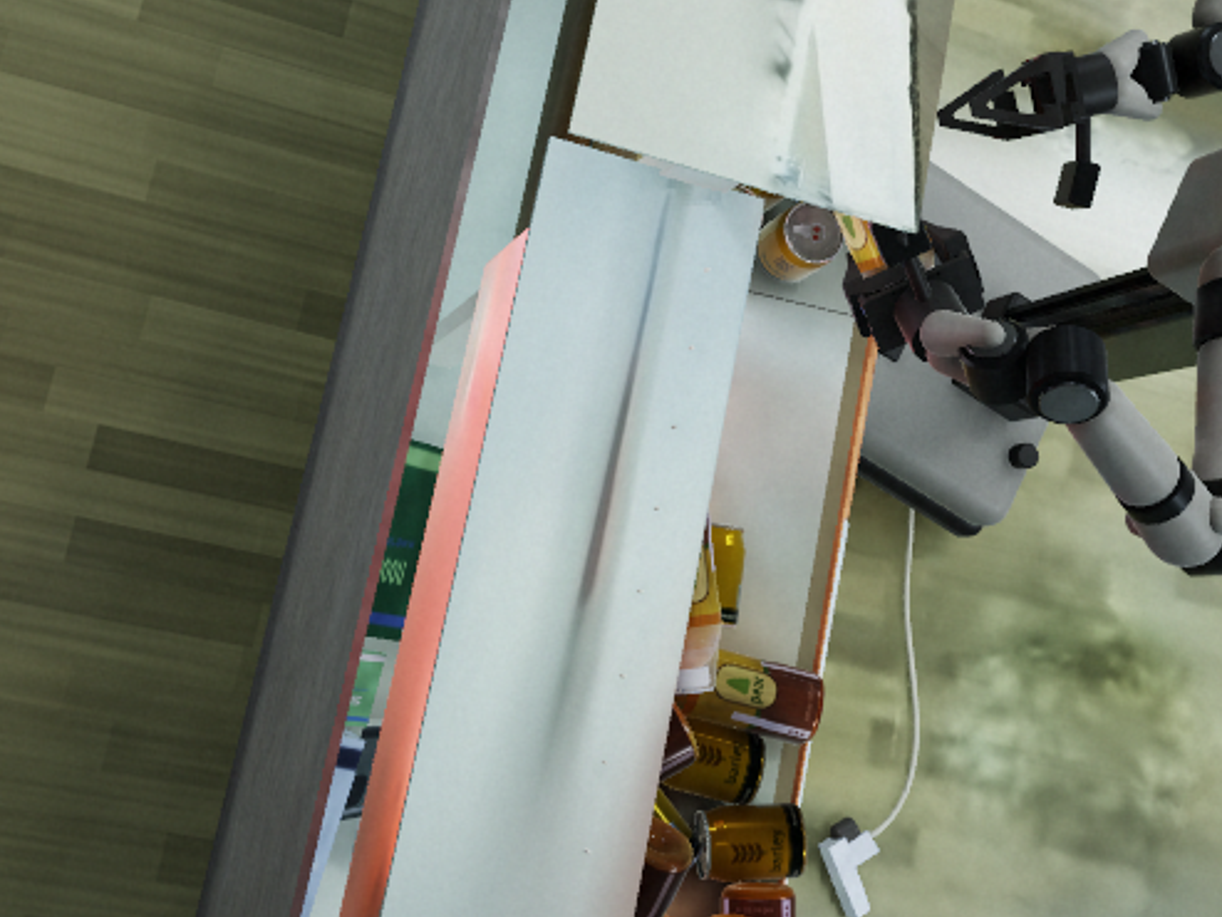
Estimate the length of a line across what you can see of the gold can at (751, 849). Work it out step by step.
Real span ≈ 6.3 cm
Edge pixels: (749, 806), (753, 879)
Span in pixels = √((753 − 749)² + (879 − 806)²) = 73 px
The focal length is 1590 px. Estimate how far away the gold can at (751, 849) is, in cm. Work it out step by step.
Distance = focal length × real span / span in pixels = 1590 × 6.3 / 73 = 137.2 cm
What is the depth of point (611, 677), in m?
1.15
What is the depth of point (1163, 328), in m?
2.02
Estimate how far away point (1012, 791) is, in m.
2.61
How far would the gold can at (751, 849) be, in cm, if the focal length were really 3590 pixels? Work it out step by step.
Distance = focal length × real span / span in pixels = 3590 × 6.3 / 73 = 309.8 cm
